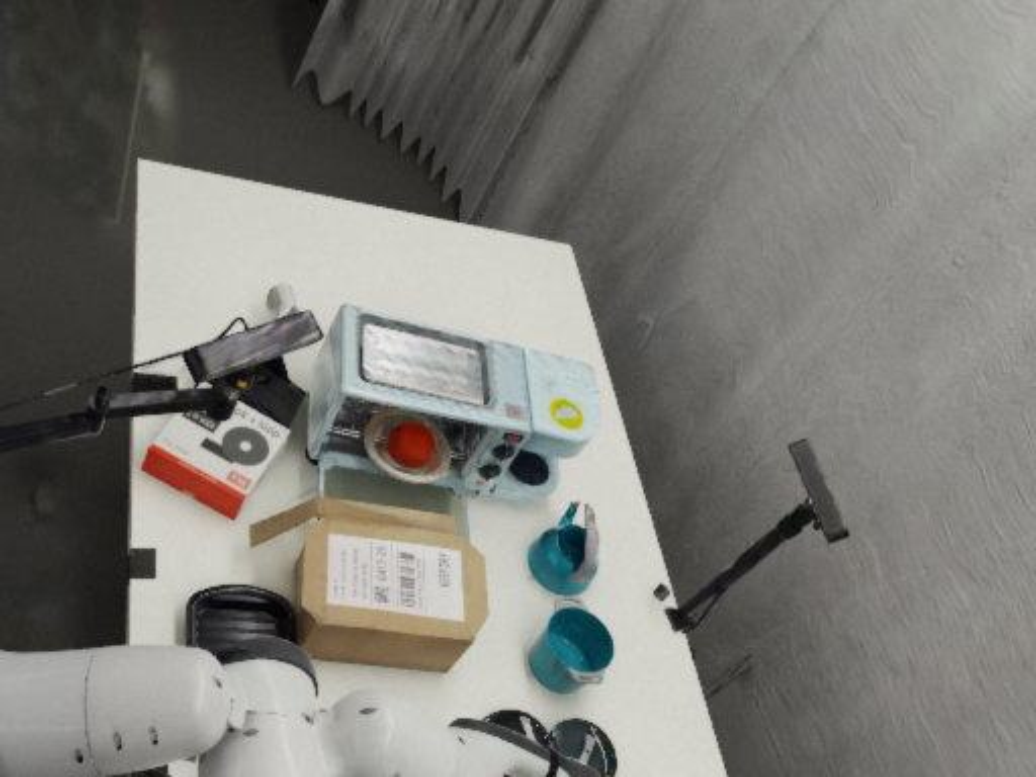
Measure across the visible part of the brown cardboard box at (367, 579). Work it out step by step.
Actual span: about 23.5 cm
Edges: (359, 663), (375, 504)
Span in pixels = sqrt((375 - 359)^2 + (663 - 504)^2) = 160 px
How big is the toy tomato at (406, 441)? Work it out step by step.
Actual span: about 7.7 cm
Edges: (394, 428), (428, 463)
Span in pixels = sqrt((428 - 394)^2 + (463 - 428)^2) = 49 px
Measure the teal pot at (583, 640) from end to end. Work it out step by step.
Actual span: about 13.5 cm
Edges: (550, 690), (593, 615)
Span in pixels = sqrt((593 - 550)^2 + (690 - 615)^2) = 86 px
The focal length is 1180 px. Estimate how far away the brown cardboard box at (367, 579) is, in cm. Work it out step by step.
Distance from the camera = focal length * actual span / span in pixels = 1180 * 23.5 / 160 = 173.3 cm
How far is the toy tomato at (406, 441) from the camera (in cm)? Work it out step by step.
Distance from the camera = focal length * actual span / span in pixels = 1180 * 7.7 / 49 = 185.4 cm
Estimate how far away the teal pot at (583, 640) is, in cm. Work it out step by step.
Distance from the camera = focal length * actual span / span in pixels = 1180 * 13.5 / 86 = 185.2 cm
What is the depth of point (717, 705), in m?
2.294
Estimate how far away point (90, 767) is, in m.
0.995
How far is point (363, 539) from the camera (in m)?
1.704
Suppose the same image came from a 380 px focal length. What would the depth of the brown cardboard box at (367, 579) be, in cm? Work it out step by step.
Distance from the camera = focal length * actual span / span in pixels = 380 * 23.5 / 160 = 55.8 cm
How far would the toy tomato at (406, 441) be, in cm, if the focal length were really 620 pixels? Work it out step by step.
Distance from the camera = focal length * actual span / span in pixels = 620 * 7.7 / 49 = 97.4 cm
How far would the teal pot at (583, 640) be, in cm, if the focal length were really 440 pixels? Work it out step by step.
Distance from the camera = focal length * actual span / span in pixels = 440 * 13.5 / 86 = 69.1 cm
